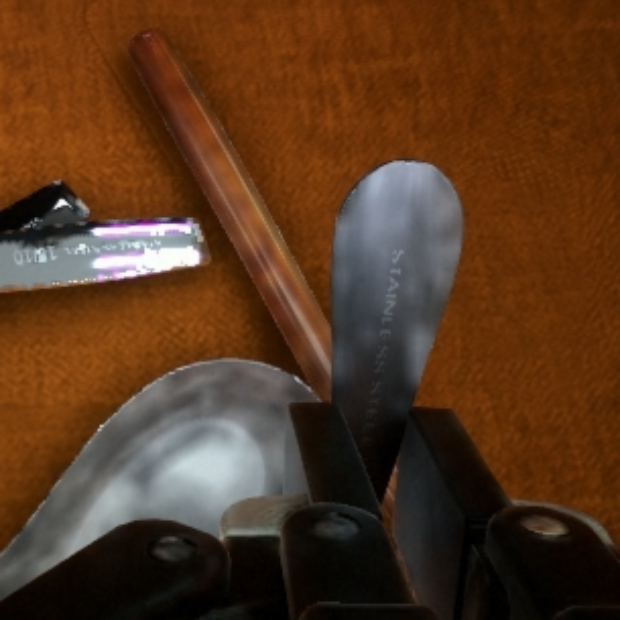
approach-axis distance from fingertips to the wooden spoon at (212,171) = 4.0 inches
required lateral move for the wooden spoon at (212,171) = left
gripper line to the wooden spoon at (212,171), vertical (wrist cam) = 1.0 inches up
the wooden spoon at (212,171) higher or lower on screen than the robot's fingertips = higher
